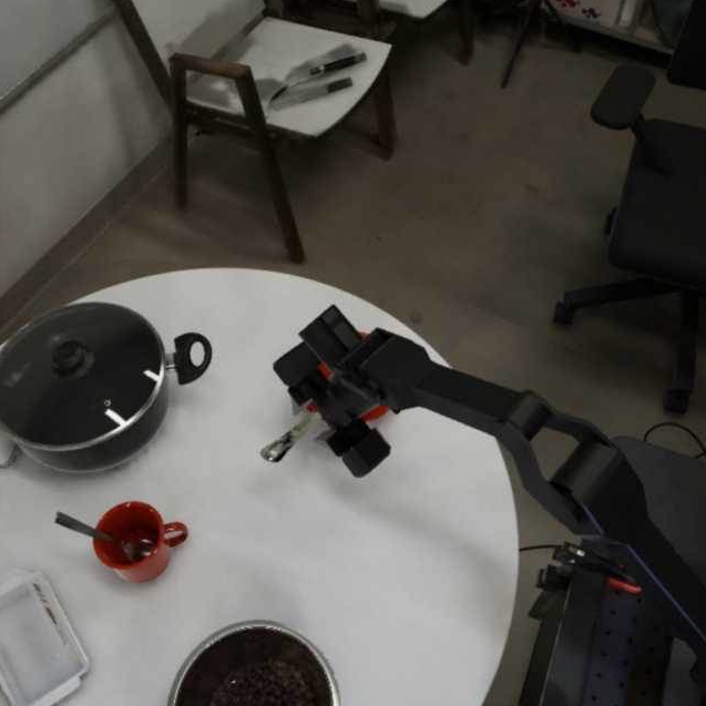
the armchair at pixel [177, 49] → the silver bowl at pixel [280, 637] length (cm): 165.9
the silver bowl at pixel [280, 637] camera distance (cm): 98.5
camera depth of the cookware at pixel [43, 377] (cm): 111.1
